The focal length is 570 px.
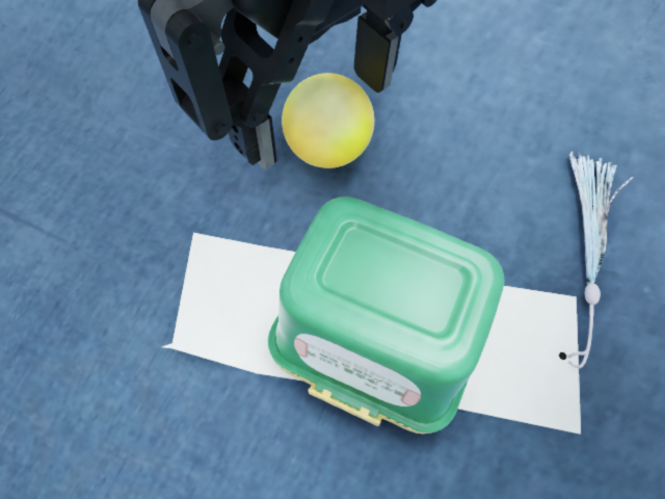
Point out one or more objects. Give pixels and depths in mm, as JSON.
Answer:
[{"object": "white bookmark", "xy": [525, 332], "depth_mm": 282}, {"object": "yellow ball", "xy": [337, 135], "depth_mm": 285}, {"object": "green lidded container", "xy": [340, 312], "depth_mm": 205}]

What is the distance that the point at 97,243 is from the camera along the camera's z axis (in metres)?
0.300

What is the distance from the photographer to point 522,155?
1.082ft

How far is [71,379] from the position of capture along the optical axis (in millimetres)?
268

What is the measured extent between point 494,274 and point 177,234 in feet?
0.560

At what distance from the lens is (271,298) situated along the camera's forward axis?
0.941ft

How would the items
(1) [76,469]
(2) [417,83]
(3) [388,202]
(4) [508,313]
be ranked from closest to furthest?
(1) [76,469] → (4) [508,313] → (3) [388,202] → (2) [417,83]

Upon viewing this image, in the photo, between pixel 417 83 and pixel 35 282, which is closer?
pixel 35 282

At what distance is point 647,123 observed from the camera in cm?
34.2

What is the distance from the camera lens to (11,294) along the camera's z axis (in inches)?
11.28

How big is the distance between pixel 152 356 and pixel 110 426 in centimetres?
3.6

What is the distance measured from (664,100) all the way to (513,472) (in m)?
0.248

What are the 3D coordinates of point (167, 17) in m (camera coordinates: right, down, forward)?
(-0.053, -0.075, 0.182)

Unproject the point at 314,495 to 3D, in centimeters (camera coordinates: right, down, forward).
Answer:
(-0.8, 10.8, 24.9)

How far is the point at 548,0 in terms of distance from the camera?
38.6 cm

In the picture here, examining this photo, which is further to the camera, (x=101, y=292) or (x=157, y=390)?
(x=101, y=292)

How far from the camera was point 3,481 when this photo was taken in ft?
0.816

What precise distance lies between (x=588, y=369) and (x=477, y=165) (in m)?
0.125
